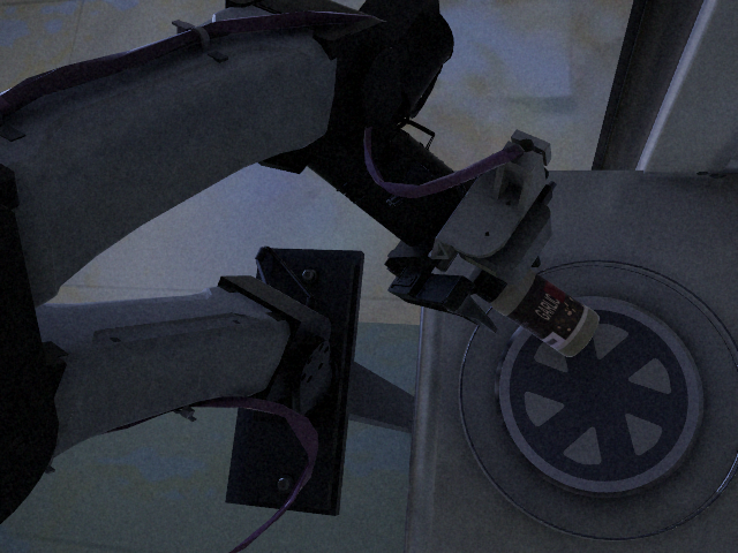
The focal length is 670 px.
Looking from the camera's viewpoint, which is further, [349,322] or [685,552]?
[349,322]

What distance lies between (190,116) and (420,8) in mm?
208

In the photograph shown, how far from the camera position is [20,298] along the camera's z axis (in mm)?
195

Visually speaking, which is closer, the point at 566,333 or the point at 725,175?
the point at 566,333

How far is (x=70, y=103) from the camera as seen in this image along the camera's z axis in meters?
0.23

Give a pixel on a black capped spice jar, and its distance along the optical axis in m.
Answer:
(574, 324), 0.492 m

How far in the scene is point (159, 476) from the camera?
1.43 metres

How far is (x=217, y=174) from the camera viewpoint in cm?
28.8

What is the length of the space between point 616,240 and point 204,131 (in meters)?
0.40

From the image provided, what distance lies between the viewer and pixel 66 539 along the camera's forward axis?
143.9 centimetres

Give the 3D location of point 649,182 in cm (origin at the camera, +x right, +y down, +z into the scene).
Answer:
(23.8, -8.0, 56.8)

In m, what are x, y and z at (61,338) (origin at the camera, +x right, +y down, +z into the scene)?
(-0.124, 0.025, 0.269)

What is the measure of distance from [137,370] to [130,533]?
1.27 meters

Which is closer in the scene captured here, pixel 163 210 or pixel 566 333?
pixel 163 210

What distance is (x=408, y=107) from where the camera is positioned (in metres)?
0.42

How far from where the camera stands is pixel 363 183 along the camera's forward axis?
41.3 cm

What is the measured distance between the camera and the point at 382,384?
822mm

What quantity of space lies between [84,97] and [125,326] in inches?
4.54
